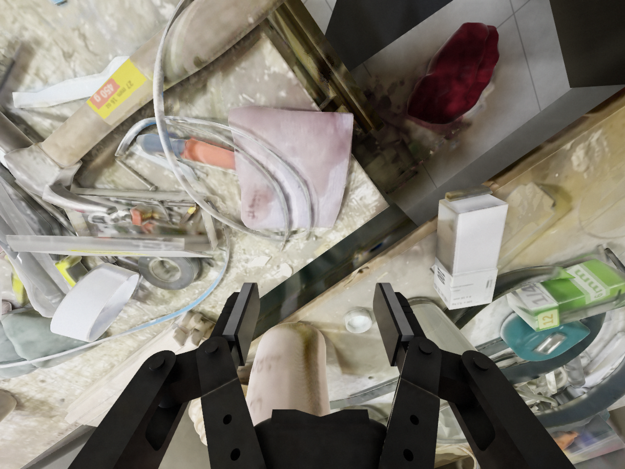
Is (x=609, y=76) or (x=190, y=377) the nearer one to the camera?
(x=190, y=377)

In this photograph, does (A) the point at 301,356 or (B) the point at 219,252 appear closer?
(A) the point at 301,356

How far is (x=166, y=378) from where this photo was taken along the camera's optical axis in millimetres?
82

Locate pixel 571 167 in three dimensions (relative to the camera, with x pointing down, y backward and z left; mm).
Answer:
(-54, -188, -211)

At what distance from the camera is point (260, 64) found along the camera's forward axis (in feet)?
0.678

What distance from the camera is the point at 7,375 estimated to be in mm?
332

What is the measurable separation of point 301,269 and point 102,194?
0.900ft

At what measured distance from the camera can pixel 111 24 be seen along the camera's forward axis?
189 millimetres

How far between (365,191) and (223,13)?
0.197 m

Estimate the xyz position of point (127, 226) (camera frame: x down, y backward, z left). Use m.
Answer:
(-0.010, -0.275, 0.222)

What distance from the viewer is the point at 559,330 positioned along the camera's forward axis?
24.2 cm

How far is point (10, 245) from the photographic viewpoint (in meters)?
0.202

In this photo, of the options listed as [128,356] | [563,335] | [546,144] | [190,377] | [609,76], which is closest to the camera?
[190,377]

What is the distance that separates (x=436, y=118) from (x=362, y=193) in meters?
0.824

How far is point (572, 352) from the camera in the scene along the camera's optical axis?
0.884 ft

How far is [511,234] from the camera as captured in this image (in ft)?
0.712

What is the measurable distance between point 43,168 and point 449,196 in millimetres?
358
